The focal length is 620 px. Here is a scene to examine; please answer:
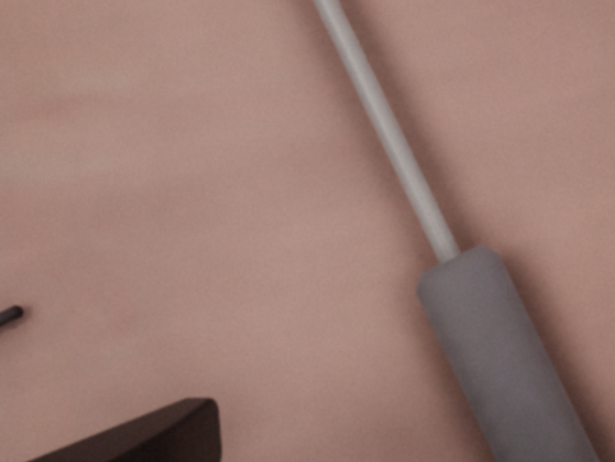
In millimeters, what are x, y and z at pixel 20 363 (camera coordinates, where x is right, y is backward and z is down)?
(-52, -137, 25)

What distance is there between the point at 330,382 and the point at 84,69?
0.078 m

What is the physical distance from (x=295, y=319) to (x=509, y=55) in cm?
6.7

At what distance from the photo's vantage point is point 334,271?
12.4 centimetres

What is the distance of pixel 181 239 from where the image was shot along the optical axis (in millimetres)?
131

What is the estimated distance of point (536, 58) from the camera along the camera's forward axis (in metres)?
0.116

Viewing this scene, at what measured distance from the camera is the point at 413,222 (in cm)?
12.1

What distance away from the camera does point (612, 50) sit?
4.45 inches

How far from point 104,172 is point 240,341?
0.042 metres

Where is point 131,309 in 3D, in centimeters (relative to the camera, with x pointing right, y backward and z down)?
(-3.2, -13.3, 1.5)

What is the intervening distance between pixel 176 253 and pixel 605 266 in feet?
0.274

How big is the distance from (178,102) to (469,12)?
6.0cm

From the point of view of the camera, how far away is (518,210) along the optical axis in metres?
0.116

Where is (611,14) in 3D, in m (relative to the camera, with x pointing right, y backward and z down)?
(0.060, -0.113, -0.043)

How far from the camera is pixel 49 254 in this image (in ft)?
0.448

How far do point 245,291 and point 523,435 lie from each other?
0.194 feet

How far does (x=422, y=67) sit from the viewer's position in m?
0.121

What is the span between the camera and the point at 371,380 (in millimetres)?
122
